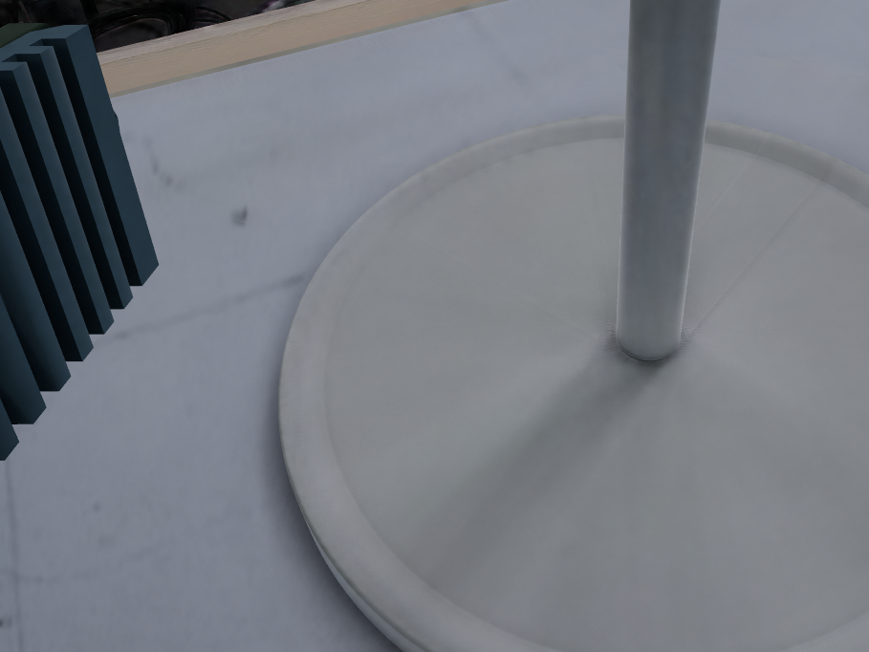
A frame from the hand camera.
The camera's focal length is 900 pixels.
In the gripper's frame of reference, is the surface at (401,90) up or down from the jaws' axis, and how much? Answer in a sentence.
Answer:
The gripper's vertical error to the surface at (401,90), expressed in its own frame, is 9.2 cm down.
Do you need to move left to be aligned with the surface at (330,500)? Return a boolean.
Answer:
true
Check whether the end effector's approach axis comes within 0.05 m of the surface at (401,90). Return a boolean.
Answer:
false
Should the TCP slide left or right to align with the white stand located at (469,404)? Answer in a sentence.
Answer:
Measured against the claw, the white stand located at (469,404) lies left.
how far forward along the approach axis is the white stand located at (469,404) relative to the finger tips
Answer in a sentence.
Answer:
The axial distance from the jaws to the white stand located at (469,404) is 11.4 cm.
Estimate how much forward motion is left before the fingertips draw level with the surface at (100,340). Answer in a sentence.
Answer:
Only counting the approach direction, the surface at (100,340) is forward of the fingertip plane by 14.7 cm.
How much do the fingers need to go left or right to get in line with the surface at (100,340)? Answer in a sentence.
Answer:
The side offset from the fingertips to the surface at (100,340) works out to 14.7 cm left.
